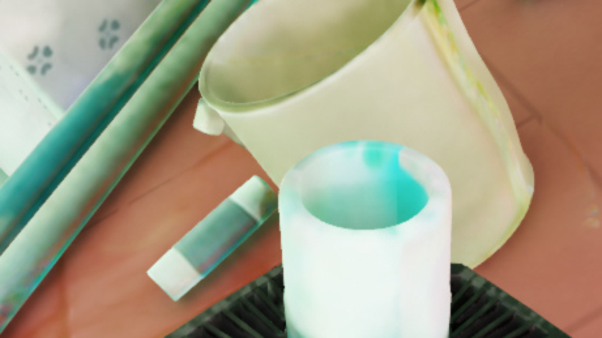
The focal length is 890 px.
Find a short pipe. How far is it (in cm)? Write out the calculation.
Pixel: (250, 217)
Edge pixels: (160, 287), (270, 187)
Size in pixels = sqrt((270 - 160)^2 + (287 - 187)^2) = 149 px
Actual size: about 6.9 cm
Depth = focal length * actual size / size in pixels = 890 * 6.9 / 149 = 41.2 cm
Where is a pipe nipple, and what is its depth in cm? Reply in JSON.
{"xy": [379, 300], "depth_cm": 10.0}
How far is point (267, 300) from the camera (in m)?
0.13
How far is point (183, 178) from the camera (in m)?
0.51
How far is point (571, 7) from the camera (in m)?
0.45
